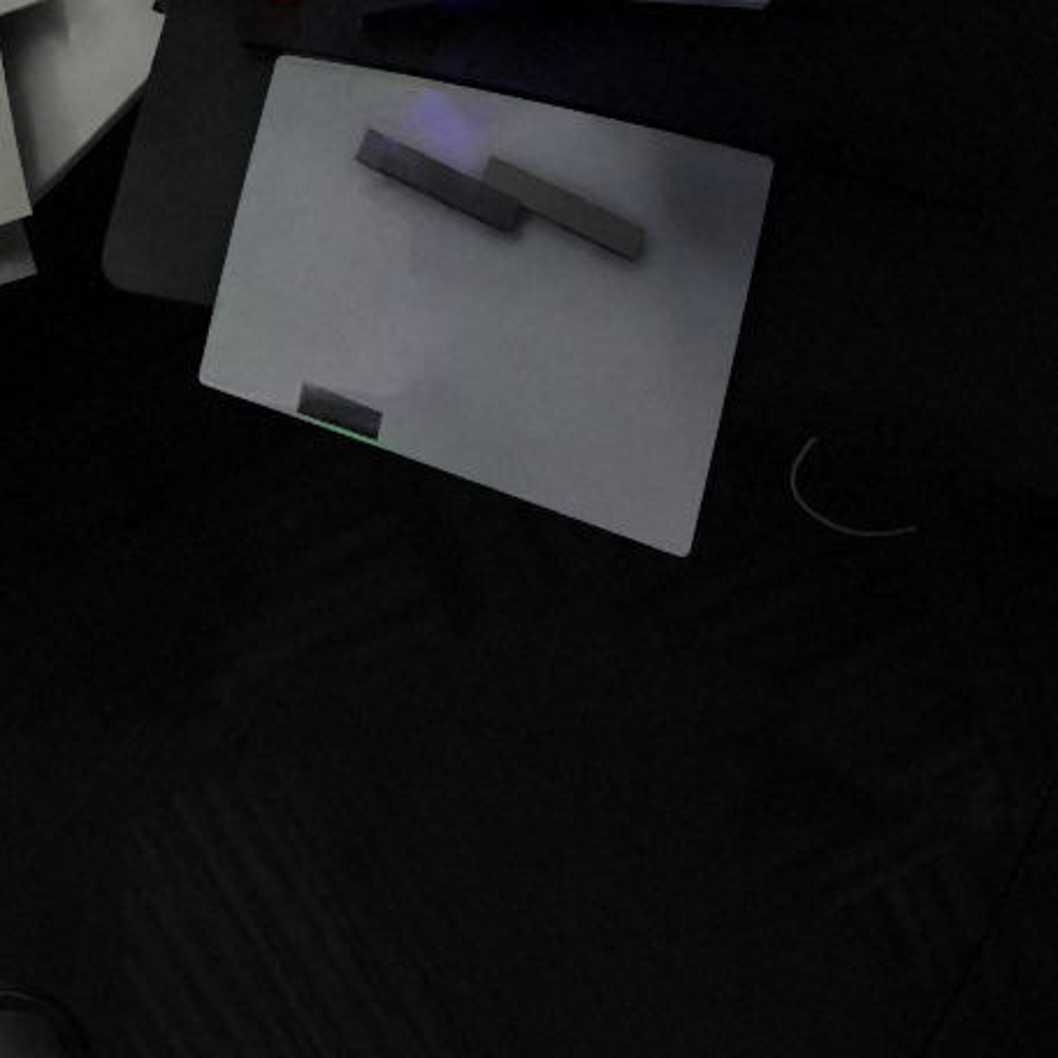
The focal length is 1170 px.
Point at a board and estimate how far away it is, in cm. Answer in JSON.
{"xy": [388, 251], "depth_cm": 62.3}
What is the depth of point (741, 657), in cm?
155.9
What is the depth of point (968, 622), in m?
1.585
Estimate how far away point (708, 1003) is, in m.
1.598
